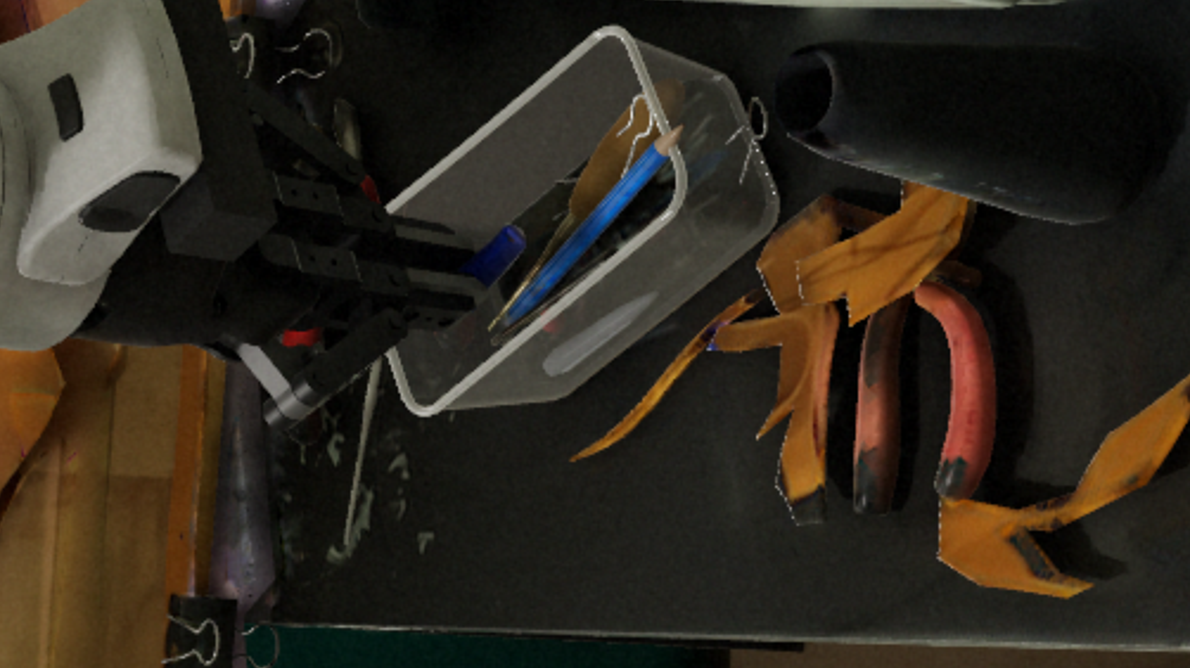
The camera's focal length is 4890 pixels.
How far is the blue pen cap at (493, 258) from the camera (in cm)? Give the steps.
Physical size ≈ 2.2 cm
Opposite edges: (476, 276), (521, 232)
Size in pixels = √((521 − 476)² + (276 − 232)²) = 63 px
Depth = focal length × physical size ÷ size in pixels = 4890 × 2.2 ÷ 63 = 170.8 cm
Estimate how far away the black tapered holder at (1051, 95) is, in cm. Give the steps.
Physical size ≈ 4.7 cm
Opposite edges: (957, 194), (976, 43)
Size in pixels = √((976 − 957)² + (194 − 43)²) = 152 px
Depth = focal length × physical size ÷ size in pixels = 4890 × 4.7 ÷ 152 = 151.2 cm
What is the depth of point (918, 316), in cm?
159.2
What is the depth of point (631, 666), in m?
2.705
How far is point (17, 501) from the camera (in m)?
1.911
